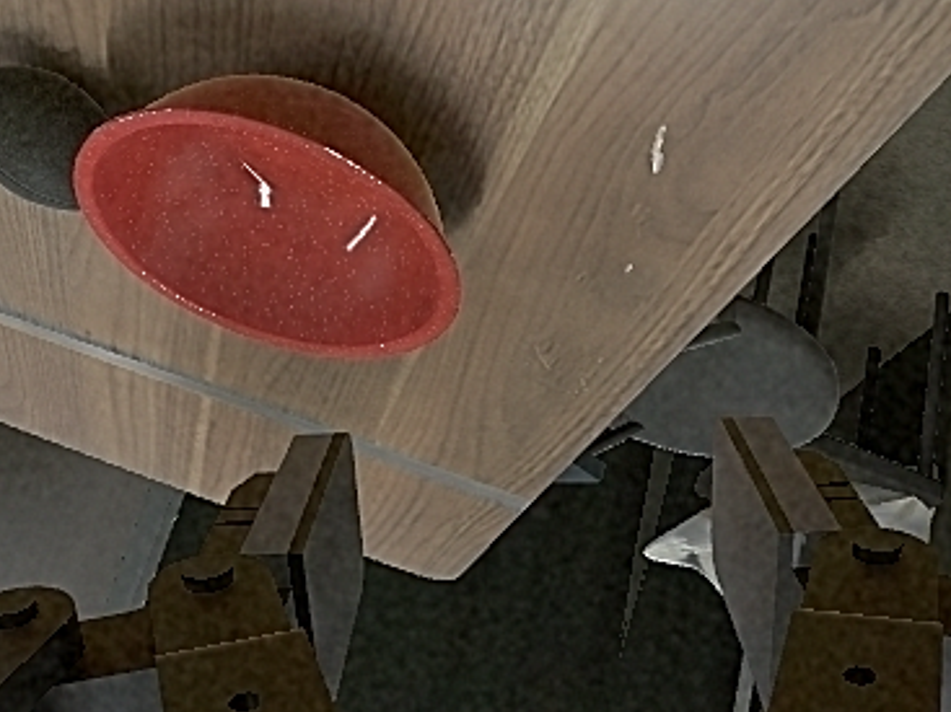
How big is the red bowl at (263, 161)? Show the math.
Real size ≈ 15.0 cm
Edge pixels: (91, 134), (461, 282)
Size in the image = √((461 - 91)² + (282 - 134)²) = 399 px
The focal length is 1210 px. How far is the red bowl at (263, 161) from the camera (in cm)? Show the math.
Depth = focal length × real size / size in the image = 1210 × 15.0 / 399 = 45.5 cm
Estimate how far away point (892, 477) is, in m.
1.692
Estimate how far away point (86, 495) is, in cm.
200.1
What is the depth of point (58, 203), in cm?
47.7
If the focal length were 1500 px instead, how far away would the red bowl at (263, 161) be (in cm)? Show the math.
Depth = focal length × real size / size in the image = 1500 × 15.0 / 399 = 56.4 cm
